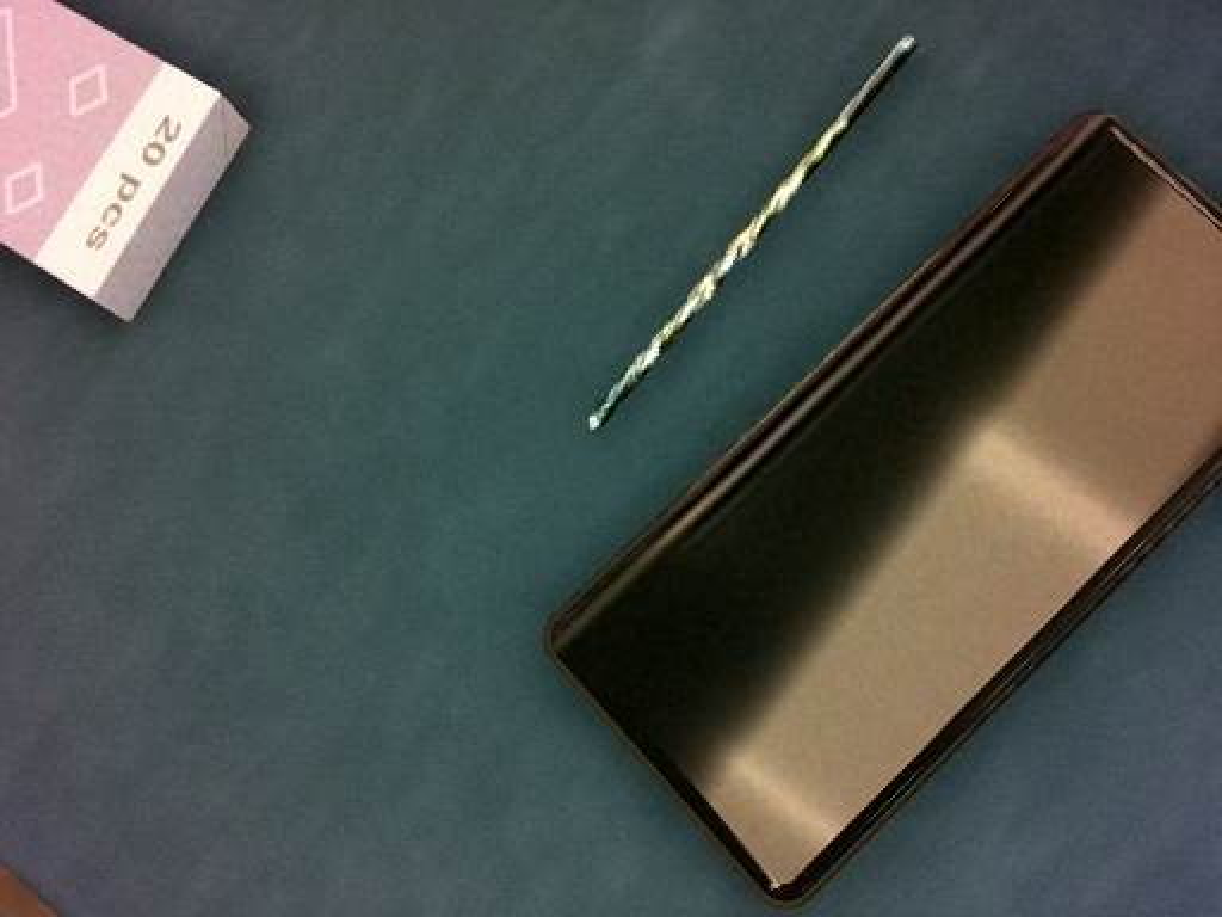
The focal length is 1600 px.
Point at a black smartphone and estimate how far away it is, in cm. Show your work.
Position in the image: (967, 397)
Endpoints: (811, 366), (1069, 636)
Size in the image = √((1069 - 811)² + (636 - 366)²) = 373 px
Physical size ≈ 7.6 cm
Distance from the camera = focal length · physical size / size in the image = 1600 · 7.6 / 373 = 32.6 cm
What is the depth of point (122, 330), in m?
0.362
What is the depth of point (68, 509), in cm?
35.6
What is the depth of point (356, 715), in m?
0.342
